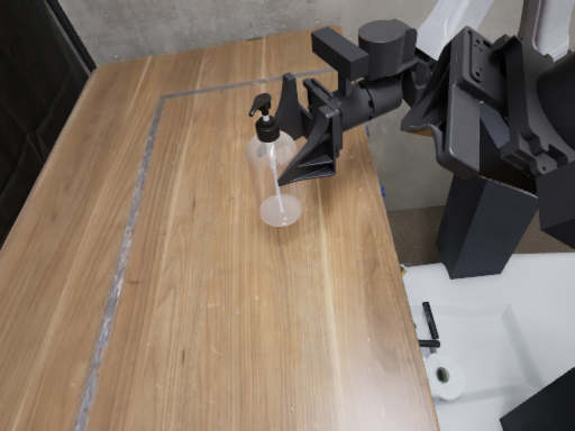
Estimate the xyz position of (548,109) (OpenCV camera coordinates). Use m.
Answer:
(0.133, -0.054, 0.195)

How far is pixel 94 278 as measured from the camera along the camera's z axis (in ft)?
2.19

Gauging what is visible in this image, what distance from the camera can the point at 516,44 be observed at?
21.8 cm

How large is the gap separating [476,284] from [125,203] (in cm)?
93.9

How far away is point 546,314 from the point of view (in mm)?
1001

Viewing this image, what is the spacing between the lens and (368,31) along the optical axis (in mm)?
474

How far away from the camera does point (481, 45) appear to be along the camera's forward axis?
23.1 cm

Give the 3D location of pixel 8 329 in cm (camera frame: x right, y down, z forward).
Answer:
(-46.0, 18.8, 63.0)

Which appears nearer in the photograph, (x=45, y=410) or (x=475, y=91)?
(x=475, y=91)

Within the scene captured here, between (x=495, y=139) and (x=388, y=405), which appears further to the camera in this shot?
(x=495, y=139)

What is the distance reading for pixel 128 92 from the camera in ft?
3.38

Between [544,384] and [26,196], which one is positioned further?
[544,384]

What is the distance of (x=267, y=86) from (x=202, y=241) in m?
0.46

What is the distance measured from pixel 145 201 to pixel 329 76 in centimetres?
52.2

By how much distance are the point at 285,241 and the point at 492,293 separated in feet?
2.36

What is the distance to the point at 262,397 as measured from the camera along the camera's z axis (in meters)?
0.51

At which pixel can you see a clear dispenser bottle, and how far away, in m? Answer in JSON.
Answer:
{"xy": [284, 211], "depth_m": 0.568}

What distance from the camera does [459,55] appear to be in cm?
22.1
